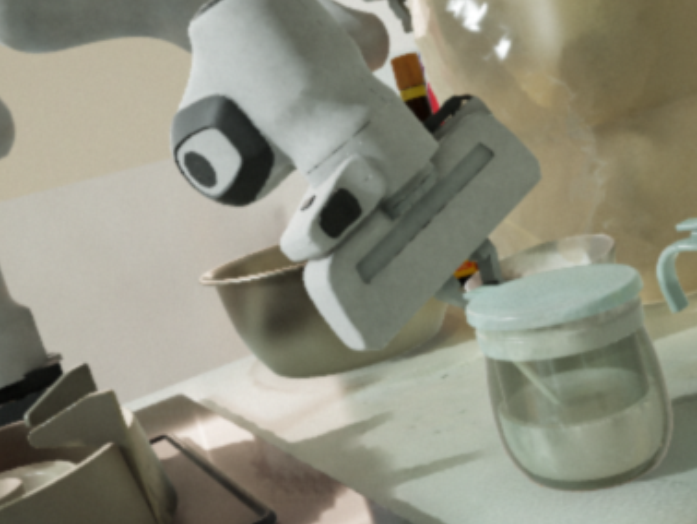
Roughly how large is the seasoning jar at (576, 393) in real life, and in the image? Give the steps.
Actual size: about 11.1 cm
Edges: (547, 271), (599, 488)
Apparent size = sqrt((599 - 547)^2 + (488 - 271)^2) = 223 px
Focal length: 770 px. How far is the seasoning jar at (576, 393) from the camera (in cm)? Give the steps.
Depth = focal length * actual size / apparent size = 770 * 11.1 / 223 = 38.3 cm
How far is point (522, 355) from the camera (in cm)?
36.0
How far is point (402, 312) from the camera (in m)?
0.526
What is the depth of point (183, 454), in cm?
54.3
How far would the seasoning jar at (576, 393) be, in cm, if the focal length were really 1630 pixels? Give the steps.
Depth = focal length * actual size / apparent size = 1630 * 11.1 / 223 = 81.1 cm
